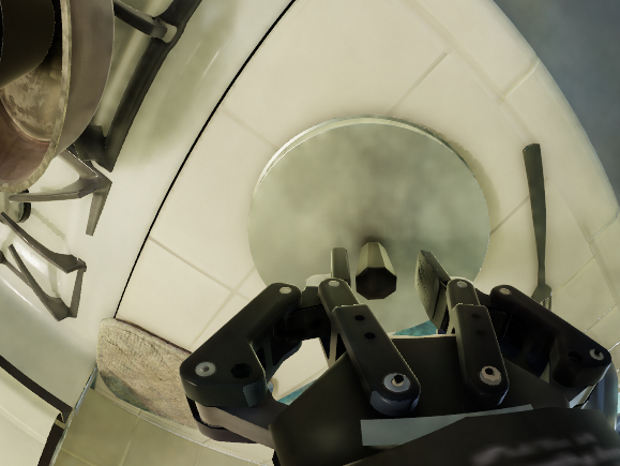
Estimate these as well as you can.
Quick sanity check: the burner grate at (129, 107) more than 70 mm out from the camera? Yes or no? Yes
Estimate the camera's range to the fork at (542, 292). Around 225 mm.
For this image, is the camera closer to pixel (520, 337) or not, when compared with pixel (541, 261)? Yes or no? Yes
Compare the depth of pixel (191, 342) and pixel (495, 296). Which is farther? pixel (191, 342)
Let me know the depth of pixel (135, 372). Somewhere near 317 mm.
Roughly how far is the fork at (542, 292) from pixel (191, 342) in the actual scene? Just about 322 mm.
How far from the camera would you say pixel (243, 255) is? About 223 mm.
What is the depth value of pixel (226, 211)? That's 205 mm.
